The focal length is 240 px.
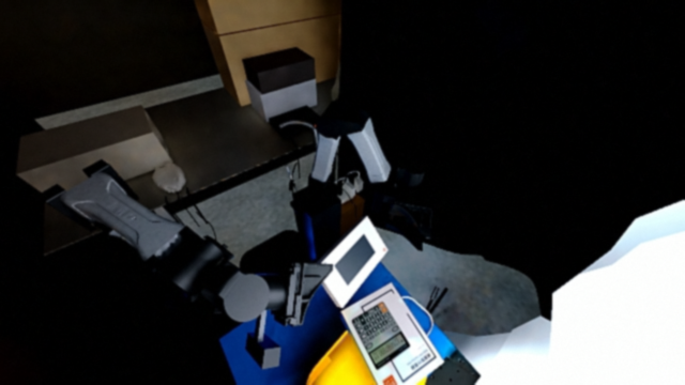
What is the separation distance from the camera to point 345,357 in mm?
502

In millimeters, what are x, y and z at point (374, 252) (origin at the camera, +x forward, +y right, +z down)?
(556, 72, 138)

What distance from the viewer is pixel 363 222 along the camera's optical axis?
1.819 feet

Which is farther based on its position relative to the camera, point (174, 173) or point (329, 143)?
point (174, 173)

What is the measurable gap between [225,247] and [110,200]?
18.3 cm

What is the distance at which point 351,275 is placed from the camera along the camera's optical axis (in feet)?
1.670

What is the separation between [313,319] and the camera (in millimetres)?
672

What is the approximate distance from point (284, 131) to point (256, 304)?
3.172ft

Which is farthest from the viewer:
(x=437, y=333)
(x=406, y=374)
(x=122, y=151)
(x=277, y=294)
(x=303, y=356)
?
(x=122, y=151)

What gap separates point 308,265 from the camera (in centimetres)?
45.1

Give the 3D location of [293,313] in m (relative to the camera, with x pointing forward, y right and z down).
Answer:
(0.407, -0.081, 0.202)

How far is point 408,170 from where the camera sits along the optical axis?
0.667 meters

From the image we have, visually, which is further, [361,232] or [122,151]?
[122,151]

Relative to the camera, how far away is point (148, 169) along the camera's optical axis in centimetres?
100.6

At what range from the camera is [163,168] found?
0.985 m

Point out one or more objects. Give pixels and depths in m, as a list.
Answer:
- calculator box (390, 343): 0.488 m

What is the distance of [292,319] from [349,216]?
94.1 centimetres

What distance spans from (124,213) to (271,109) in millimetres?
979
